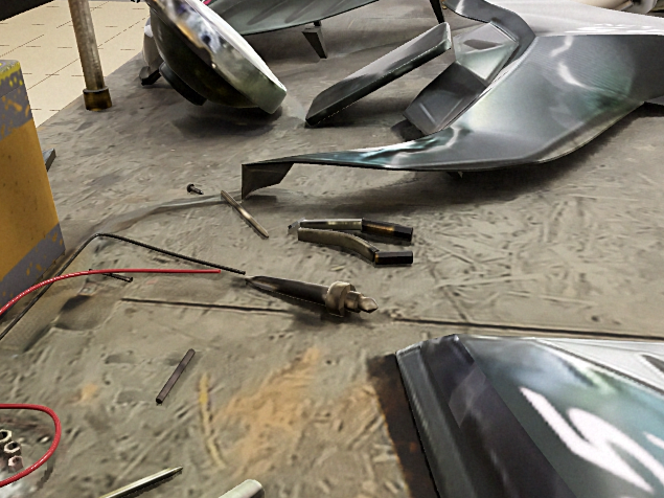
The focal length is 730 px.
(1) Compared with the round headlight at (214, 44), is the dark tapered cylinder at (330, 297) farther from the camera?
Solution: No
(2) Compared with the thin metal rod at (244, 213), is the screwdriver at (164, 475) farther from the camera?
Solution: No
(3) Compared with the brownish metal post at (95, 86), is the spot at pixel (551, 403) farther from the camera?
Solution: No
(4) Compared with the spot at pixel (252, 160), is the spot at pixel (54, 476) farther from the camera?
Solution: No
